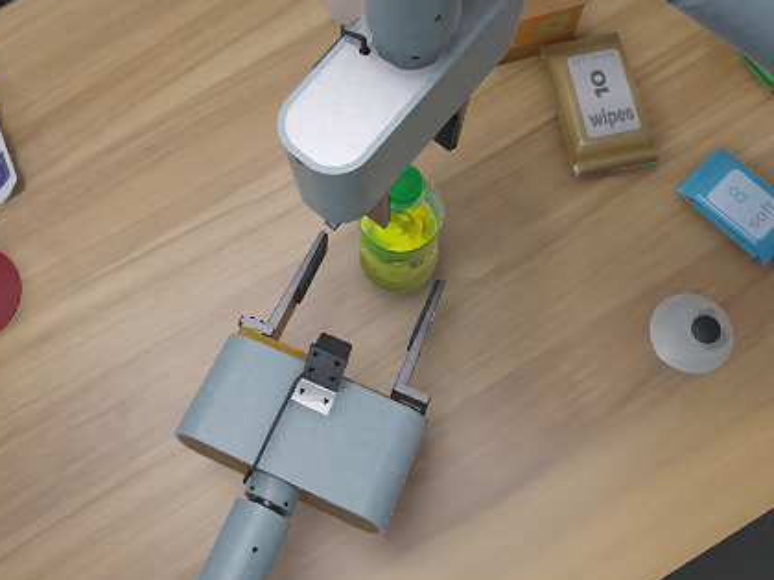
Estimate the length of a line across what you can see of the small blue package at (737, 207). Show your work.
Actual size ≈ 5.5 cm
Edge pixels: (720, 228), (762, 179)
Size in the image = √((762 − 720)² + (228 − 179)²) = 65 px
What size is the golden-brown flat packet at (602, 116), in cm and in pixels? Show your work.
Actual size ≈ 12.6 cm
Edge pixels: (580, 38), (617, 169)
Size in the image = √((617 − 580)² + (169 − 38)²) = 136 px
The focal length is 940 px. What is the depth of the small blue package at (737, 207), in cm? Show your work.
Distance = focal length × actual size ÷ size in the image = 940 × 5.5 ÷ 65 = 79.5 cm
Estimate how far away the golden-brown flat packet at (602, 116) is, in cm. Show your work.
Distance = focal length × actual size ÷ size in the image = 940 × 12.6 ÷ 136 = 87.1 cm
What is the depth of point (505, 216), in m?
0.82
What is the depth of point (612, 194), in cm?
81.9
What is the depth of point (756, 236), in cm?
77.8
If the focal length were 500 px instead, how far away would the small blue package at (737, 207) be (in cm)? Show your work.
Distance = focal length × actual size ÷ size in the image = 500 × 5.5 ÷ 65 = 42.3 cm
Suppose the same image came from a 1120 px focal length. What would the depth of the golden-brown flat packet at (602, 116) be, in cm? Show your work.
Distance = focal length × actual size ÷ size in the image = 1120 × 12.6 ÷ 136 = 103.8 cm
